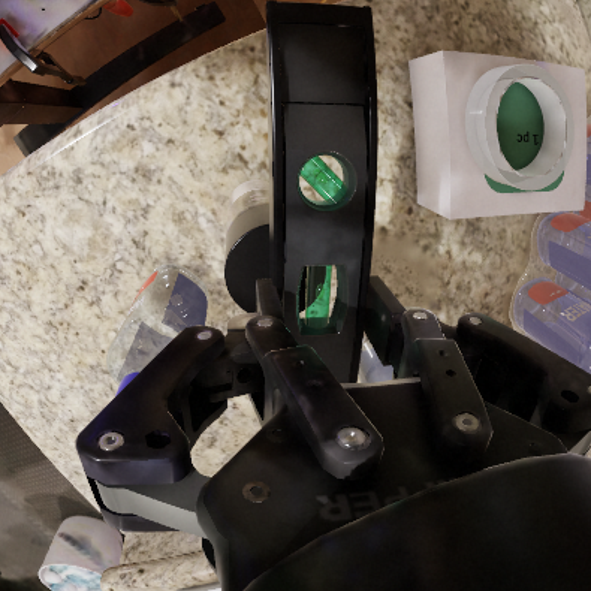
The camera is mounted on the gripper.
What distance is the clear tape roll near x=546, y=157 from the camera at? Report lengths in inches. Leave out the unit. 11.7
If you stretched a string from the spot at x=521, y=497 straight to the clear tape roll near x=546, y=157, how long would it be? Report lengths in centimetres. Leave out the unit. 34.9
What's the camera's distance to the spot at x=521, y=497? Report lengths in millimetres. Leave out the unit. 38
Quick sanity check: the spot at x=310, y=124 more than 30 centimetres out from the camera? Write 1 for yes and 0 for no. 0
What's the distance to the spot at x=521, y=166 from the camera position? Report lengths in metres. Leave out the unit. 0.312
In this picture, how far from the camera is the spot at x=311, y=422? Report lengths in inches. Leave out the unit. 3.1
